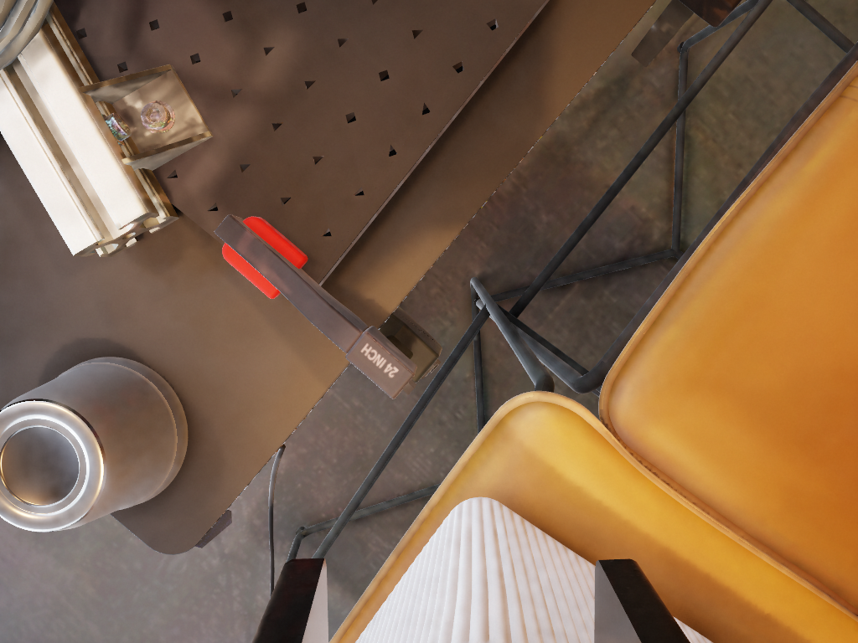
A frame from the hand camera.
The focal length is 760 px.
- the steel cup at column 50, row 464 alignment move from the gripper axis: Left: 16.5 centimetres and down: 3.1 centimetres.
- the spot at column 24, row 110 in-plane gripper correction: Left: 18.2 centimetres and up: 11.9 centimetres.
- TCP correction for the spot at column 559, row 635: Right: 3.9 centimetres and down: 7.3 centimetres.
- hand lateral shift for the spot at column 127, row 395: Left: 14.5 centimetres.
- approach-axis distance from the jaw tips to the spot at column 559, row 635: 12.4 centimetres.
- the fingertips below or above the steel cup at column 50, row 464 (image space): Below.
